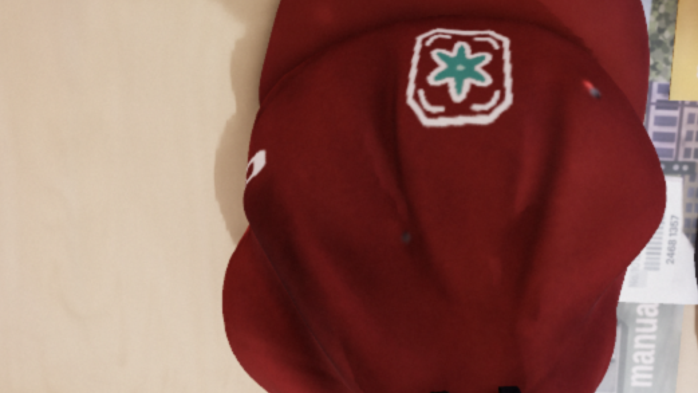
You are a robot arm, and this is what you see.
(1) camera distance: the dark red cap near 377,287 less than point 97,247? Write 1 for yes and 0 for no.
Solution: 1
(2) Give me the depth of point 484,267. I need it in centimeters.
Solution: 17.1cm.
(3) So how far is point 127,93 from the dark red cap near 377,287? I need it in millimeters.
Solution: 180mm.
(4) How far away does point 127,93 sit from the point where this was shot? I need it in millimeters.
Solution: 278mm.
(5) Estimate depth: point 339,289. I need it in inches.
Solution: 6.8in.
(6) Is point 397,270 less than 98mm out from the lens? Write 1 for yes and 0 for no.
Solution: 0
